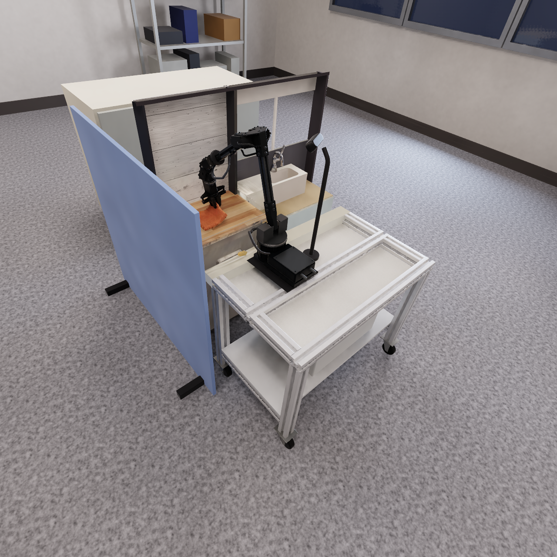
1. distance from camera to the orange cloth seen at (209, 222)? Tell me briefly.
Maybe 1262 millimetres.
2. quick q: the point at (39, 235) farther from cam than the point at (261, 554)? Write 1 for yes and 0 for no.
1
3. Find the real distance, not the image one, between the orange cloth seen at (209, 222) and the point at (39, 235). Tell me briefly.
Roughly 1307 millimetres.
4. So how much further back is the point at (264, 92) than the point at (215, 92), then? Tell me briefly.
About 194 millimetres.
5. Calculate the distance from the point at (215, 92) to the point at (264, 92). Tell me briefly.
Estimated: 266 millimetres.
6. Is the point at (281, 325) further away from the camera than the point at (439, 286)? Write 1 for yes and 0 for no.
0
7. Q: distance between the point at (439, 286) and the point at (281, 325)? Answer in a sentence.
That's roughly 1259 millimetres.
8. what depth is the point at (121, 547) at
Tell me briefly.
1000 millimetres, roughly.
